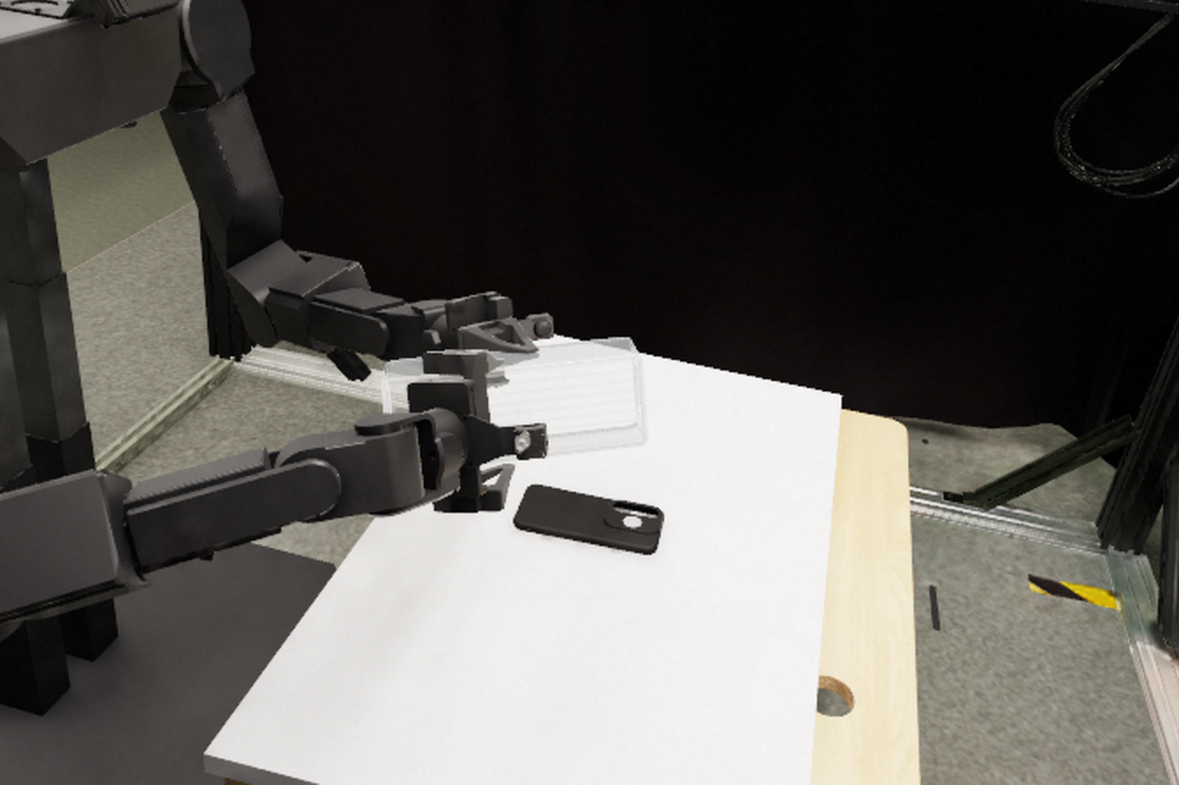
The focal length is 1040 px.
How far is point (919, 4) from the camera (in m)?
2.000
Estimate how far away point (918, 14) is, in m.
2.011
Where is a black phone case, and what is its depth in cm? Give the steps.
Position in the image: (554, 508)
Edge pixels: (518, 504), (660, 532)
Apparent size = sqrt((660 - 518)^2 + (532 - 504)^2) = 145 px
Physical size: about 16.4 cm
Distance from the camera = focal length * physical size / apparent size = 1040 * 16.4 / 145 = 117.6 cm
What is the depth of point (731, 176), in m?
2.279
